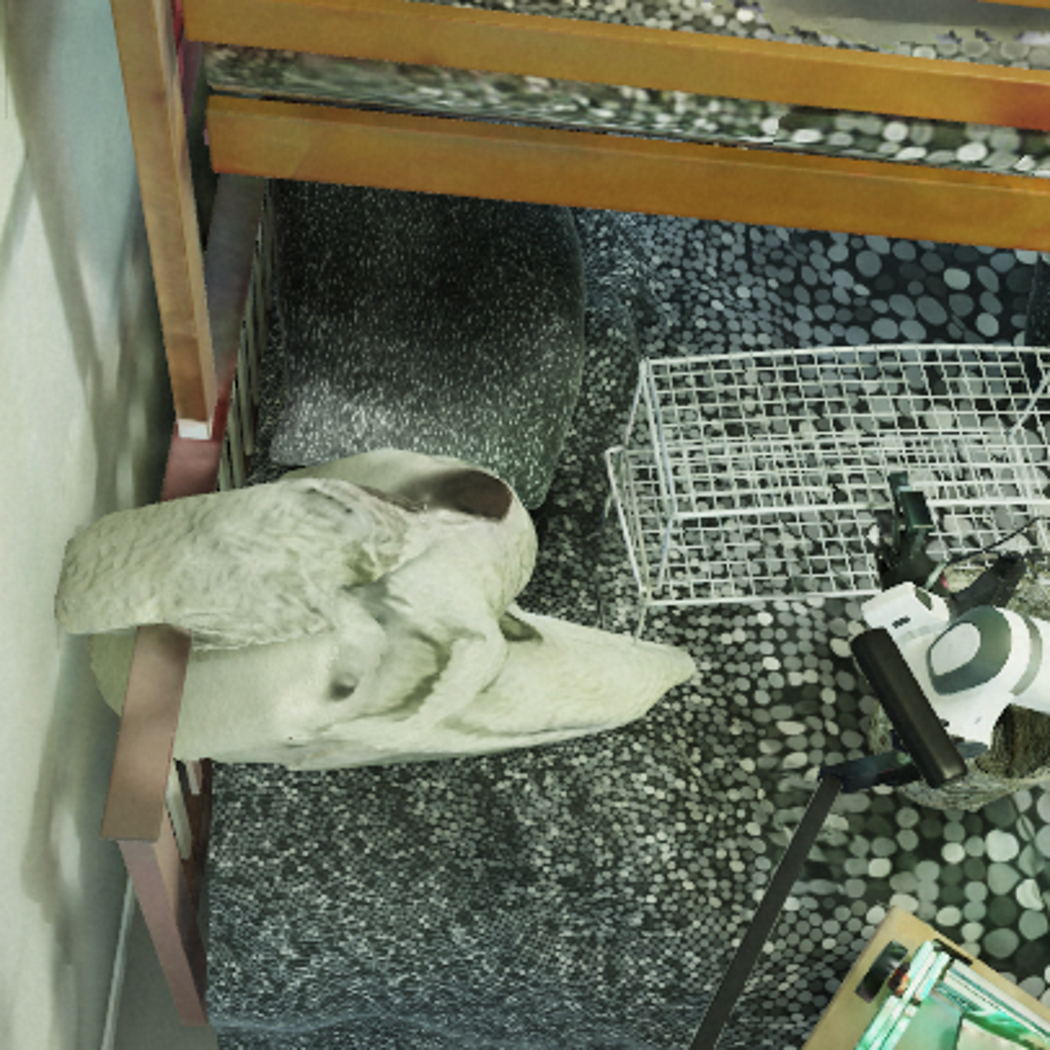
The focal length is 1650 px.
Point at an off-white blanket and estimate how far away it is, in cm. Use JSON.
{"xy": [368, 552], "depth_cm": 202.7}
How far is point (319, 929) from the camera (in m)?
2.14
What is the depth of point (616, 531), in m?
2.35
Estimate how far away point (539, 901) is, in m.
2.15
